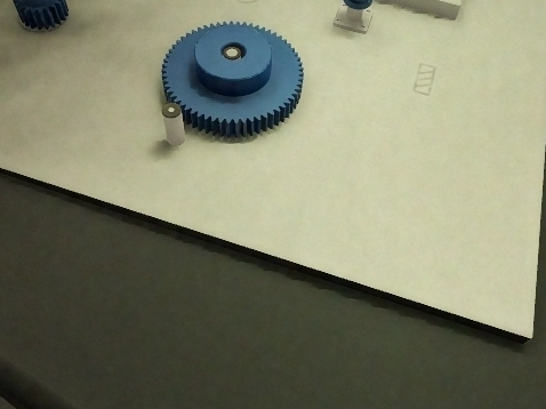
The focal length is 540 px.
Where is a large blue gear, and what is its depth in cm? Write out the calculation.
Position in the image: (233, 94)
Opposite edges: (161, 69), (301, 89)
Size in the image = sqrt((301 - 161)**2 + (89 - 69)**2) = 141 px
Physical size ~ 6.2 cm
Distance = focal length * physical size / size in the image = 540 * 6.2 / 141 = 23.7 cm
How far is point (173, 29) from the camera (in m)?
0.263
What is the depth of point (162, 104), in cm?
23.7
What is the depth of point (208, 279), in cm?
20.1
